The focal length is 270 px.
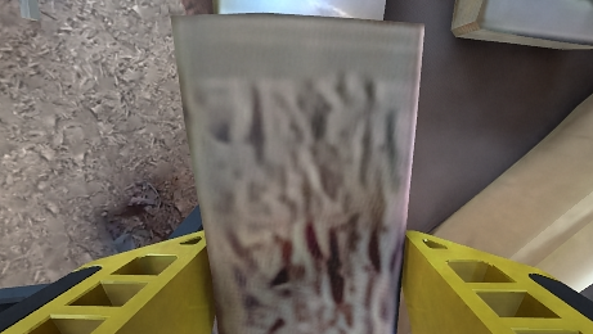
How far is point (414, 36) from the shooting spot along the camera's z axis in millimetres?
59

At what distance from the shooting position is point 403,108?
65 millimetres

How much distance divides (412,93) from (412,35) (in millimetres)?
13

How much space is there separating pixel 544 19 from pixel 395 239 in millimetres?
112

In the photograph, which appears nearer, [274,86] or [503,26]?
[274,86]

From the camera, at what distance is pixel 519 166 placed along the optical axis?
15.1cm

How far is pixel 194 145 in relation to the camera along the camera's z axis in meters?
0.064

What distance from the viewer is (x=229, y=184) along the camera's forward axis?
68 mm

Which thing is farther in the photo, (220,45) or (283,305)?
(283,305)

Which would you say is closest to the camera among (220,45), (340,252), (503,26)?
(220,45)

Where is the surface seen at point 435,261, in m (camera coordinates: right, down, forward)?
(0.035, 0.024, 0.069)

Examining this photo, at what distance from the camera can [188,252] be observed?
0.078 metres

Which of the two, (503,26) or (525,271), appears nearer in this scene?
(525,271)

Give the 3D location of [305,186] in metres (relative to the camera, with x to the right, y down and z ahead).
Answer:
(0.002, 0.005, 0.071)

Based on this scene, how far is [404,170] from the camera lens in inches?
2.85

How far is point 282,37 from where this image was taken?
56 mm

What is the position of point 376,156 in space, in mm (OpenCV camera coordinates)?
(21, -3, 70)

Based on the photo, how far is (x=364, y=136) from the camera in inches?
2.64

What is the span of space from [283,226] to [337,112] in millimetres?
34

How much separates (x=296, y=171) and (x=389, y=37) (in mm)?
39

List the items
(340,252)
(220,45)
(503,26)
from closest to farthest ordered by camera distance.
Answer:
(220,45) < (340,252) < (503,26)

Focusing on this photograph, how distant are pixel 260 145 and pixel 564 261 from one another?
0.482 ft
